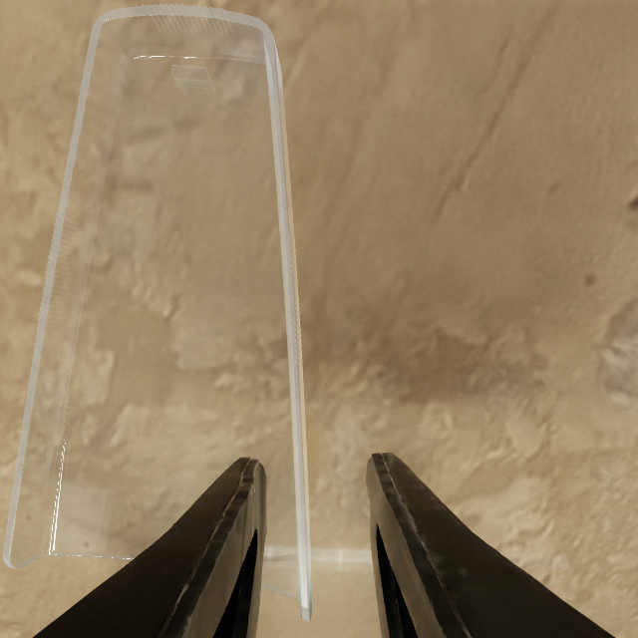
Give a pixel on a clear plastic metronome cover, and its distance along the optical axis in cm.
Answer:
(209, 176), 10.4 cm

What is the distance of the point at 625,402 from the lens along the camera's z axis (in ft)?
0.343

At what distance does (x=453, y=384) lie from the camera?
4.26 inches

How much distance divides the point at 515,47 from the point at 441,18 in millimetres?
18

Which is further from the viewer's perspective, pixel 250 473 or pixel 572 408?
pixel 572 408

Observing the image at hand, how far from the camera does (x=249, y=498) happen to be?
0.072 metres

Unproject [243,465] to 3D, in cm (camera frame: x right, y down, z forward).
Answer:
(-1.5, 3.0, 8.6)

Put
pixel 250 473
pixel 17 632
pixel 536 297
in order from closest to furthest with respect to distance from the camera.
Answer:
pixel 250 473 < pixel 536 297 < pixel 17 632

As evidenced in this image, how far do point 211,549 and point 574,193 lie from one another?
0.341ft

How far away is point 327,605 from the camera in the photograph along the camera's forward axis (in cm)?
12.2

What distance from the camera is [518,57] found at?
0.314 feet

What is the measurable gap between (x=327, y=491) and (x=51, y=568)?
3.54 inches

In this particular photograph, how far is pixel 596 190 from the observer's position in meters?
0.098

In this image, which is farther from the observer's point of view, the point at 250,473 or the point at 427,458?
the point at 427,458

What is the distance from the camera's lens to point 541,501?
111mm

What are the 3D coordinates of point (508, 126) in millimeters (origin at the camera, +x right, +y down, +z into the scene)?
(44, -45, 98)

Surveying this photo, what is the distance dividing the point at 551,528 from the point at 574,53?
11.6 cm

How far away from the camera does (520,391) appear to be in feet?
0.350
